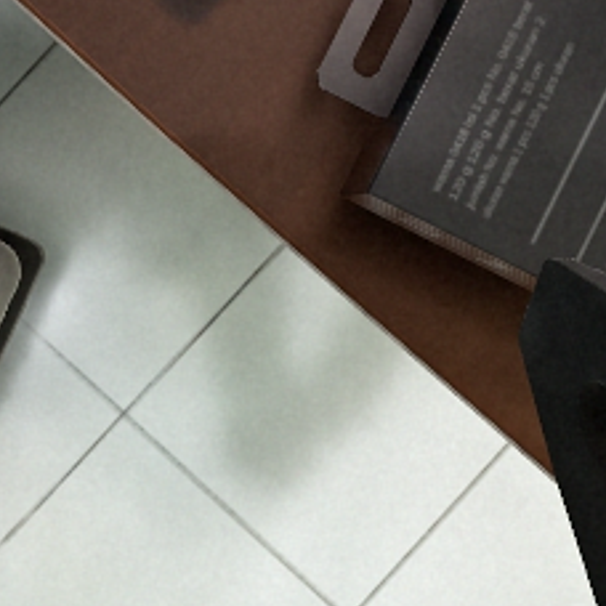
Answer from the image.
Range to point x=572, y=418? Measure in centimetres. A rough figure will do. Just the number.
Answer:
9
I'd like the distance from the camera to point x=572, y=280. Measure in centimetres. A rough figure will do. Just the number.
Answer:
9
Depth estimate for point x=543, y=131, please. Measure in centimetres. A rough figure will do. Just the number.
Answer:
20
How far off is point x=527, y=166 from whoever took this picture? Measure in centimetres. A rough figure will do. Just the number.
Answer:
20
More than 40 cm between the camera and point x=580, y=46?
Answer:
no
